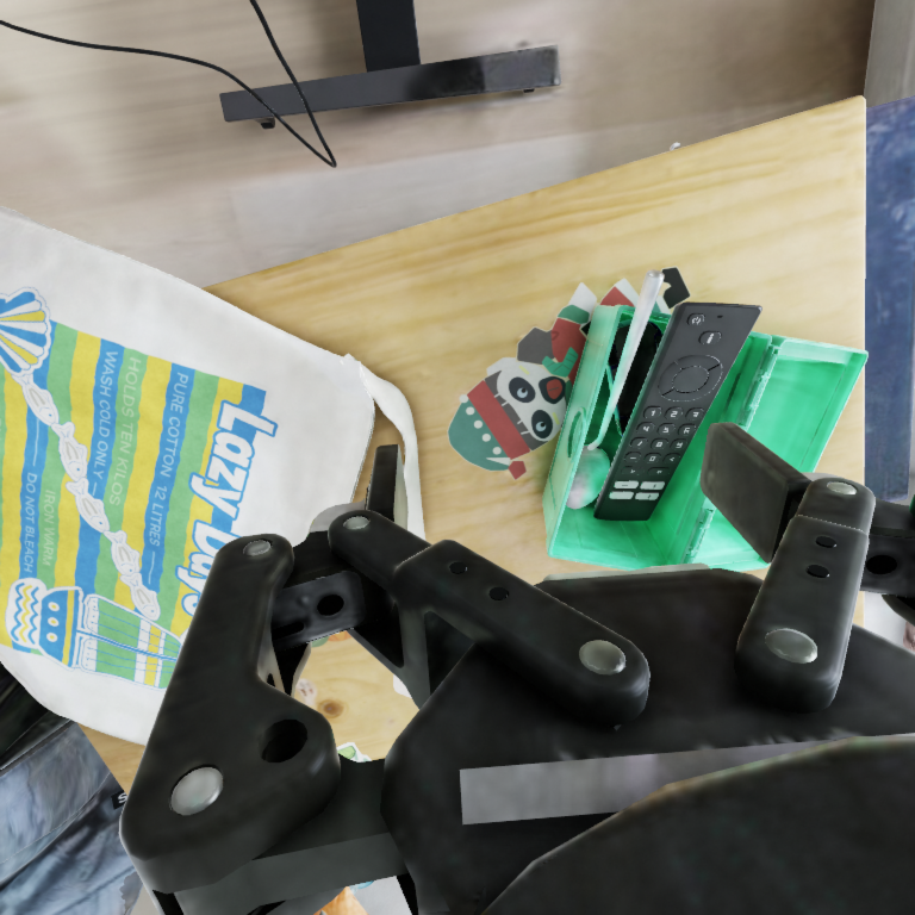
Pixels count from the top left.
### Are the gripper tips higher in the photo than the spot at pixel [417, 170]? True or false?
False.

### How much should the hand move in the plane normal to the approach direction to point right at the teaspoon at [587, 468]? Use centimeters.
It's 6.3 cm right and 8.8 cm down in the gripper's frame.

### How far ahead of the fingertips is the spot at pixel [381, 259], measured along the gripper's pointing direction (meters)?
0.177 m from the fingertips.

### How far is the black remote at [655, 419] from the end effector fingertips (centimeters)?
14.1 cm, roughly.

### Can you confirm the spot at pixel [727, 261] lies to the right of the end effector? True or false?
true

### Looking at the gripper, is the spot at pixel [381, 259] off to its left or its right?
It's left for the spot at pixel [381, 259].

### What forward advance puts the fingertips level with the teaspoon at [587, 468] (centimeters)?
15.5 cm forward.

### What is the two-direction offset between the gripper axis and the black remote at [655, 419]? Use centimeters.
Shift 8.1 cm right and 3.7 cm down.

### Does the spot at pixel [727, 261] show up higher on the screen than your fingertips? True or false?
True.

